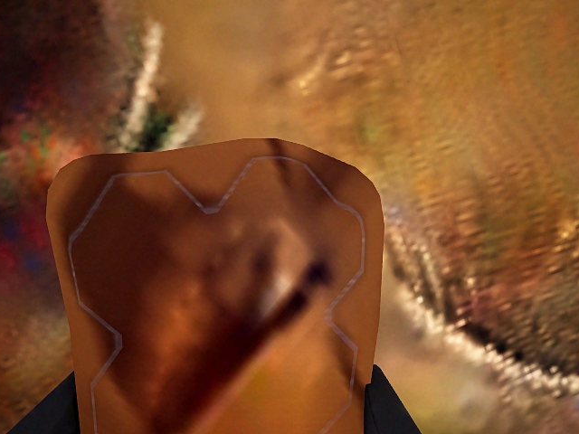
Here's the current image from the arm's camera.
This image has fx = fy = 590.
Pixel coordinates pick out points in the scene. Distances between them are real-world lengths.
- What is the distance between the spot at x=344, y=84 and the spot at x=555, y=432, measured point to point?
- 16.4 centimetres or so.
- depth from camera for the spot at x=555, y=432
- Depth: 24.1 centimetres.
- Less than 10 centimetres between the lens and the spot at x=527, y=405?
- No
